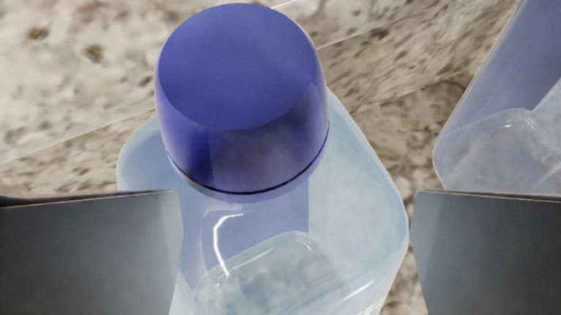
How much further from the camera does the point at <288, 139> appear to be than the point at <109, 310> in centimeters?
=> roughly 2.4 cm
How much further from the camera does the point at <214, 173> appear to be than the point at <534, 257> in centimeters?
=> roughly 3.7 cm
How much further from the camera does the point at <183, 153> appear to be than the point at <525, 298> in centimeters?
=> roughly 3.4 cm
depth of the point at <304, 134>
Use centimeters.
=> roughly 10.0 cm
